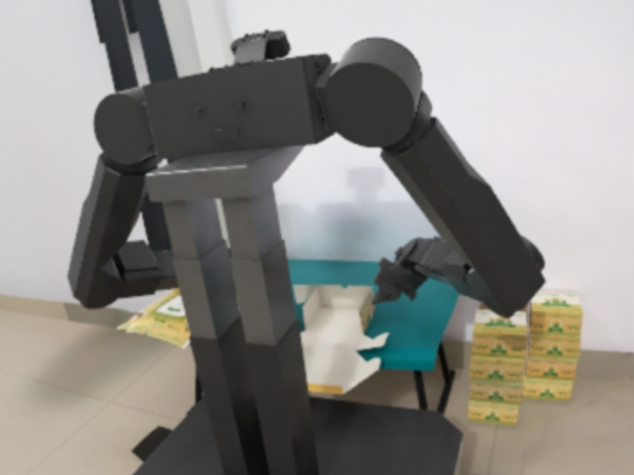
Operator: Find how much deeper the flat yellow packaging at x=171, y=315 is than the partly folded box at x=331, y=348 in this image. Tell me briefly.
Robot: It's 190 millimetres deeper.
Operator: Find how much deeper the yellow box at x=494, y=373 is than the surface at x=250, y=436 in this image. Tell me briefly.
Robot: It's 440 millimetres deeper.
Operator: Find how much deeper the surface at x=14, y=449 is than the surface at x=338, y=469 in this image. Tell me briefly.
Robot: It's 441 millimetres deeper.
